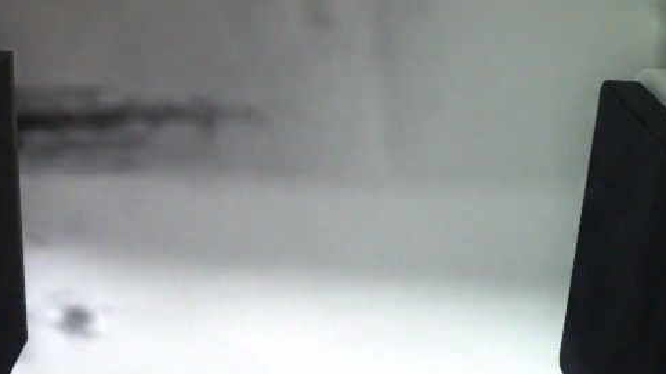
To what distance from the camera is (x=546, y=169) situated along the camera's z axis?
0.133 meters

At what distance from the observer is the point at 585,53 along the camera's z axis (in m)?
0.125

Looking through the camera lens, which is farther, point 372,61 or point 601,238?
point 372,61

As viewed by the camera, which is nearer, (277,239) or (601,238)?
(601,238)

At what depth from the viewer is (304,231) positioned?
0.459ft

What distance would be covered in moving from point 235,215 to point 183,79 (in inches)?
0.80

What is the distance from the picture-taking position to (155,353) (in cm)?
15.2

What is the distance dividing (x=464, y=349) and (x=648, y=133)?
0.075 metres

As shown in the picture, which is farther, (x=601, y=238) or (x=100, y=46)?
(x=100, y=46)

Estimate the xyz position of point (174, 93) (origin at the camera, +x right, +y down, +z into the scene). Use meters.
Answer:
(-0.019, -0.012, 0.130)

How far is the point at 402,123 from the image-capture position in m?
0.131

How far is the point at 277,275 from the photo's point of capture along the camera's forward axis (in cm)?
14.4

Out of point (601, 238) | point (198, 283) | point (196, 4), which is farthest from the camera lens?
point (198, 283)

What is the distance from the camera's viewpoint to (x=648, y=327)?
0.252 feet

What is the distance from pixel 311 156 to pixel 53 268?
4.0 cm

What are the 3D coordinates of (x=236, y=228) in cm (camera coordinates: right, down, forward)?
(-1.3, 0.5, 14.0)

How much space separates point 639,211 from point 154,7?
67 millimetres

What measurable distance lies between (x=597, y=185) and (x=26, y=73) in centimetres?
7.3

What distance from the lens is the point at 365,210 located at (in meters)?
0.138

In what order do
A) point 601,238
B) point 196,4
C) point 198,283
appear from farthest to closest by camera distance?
point 198,283, point 196,4, point 601,238

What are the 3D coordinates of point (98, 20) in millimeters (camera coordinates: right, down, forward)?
(-28, -20, 126)

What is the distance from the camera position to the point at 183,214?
0.458ft
